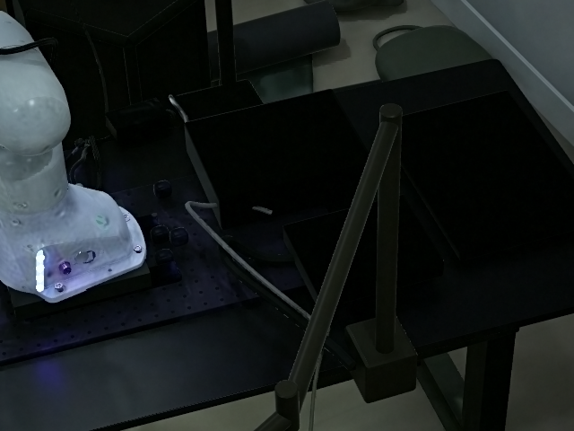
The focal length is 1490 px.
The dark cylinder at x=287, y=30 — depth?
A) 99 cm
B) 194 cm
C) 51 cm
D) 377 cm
D
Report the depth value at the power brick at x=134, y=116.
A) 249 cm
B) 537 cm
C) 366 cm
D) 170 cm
A
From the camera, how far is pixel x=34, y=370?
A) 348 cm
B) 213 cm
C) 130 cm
B
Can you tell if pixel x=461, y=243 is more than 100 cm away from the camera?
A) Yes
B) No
A
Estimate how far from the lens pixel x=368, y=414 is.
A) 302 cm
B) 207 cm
A
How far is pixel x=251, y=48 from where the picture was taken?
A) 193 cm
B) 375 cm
B
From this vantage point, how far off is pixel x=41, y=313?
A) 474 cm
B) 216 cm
B
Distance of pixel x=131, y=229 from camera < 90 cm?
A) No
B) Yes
A
